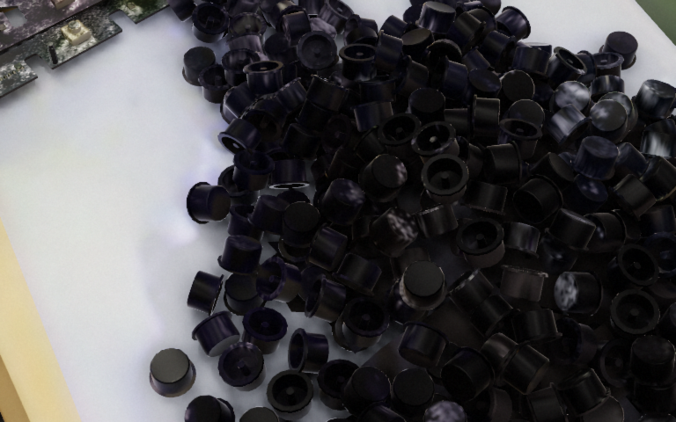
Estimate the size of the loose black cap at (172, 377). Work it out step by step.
Actual span ≈ 2.2 cm
Edges: (172, 347), (172, 397)
Apparent span = 397 − 347 = 50 px
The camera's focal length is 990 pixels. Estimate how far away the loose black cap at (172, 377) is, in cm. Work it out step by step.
Depth = focal length × actual span / apparent span = 990 × 2.2 / 50 = 43.6 cm
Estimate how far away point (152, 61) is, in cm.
54.3
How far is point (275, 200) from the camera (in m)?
0.465
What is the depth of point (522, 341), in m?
0.408
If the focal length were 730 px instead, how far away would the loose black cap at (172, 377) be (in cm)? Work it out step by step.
Depth = focal length × actual span / apparent span = 730 × 2.2 / 50 = 32.1 cm
